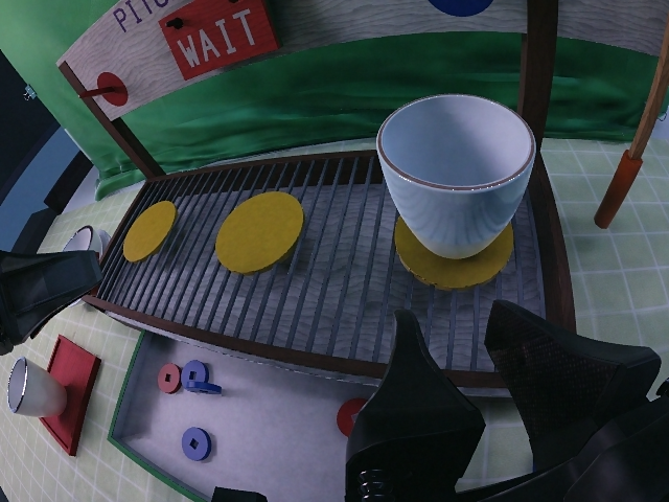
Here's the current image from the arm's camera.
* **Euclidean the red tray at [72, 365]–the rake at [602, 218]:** 61.8 cm.
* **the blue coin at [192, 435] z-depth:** 21.4 cm.
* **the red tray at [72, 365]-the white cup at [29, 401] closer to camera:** The white cup.
